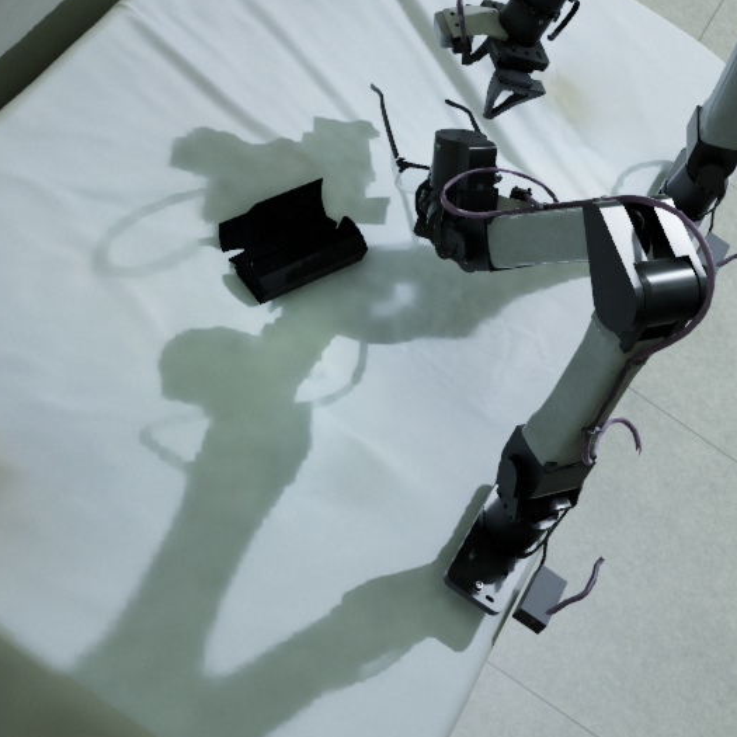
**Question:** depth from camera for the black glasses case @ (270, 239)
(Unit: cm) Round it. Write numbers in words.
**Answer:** two hundred one centimetres

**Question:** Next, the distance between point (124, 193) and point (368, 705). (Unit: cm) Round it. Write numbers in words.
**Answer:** sixty-four centimetres

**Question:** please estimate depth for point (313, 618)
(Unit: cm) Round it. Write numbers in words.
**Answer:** one hundred seventy-six centimetres

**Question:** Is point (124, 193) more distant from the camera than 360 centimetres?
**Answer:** nope

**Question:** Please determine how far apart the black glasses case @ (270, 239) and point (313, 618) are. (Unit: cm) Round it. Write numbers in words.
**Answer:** forty-seven centimetres

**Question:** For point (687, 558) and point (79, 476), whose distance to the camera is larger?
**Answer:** point (687, 558)

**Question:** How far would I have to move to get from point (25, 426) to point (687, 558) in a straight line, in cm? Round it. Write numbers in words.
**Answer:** one hundred twenty-seven centimetres

